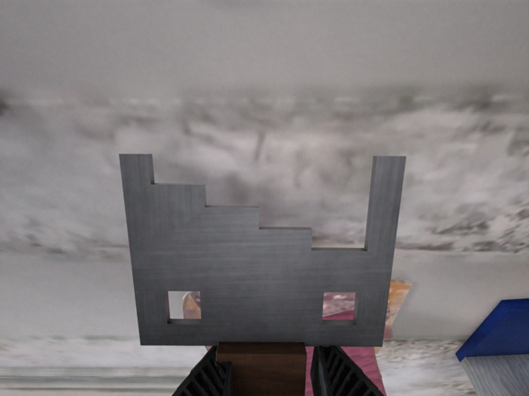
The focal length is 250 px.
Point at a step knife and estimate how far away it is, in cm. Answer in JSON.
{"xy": [209, 246], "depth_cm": 9.0}
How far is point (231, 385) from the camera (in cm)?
9.2
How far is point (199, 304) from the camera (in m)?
0.194
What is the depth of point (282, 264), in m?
0.092
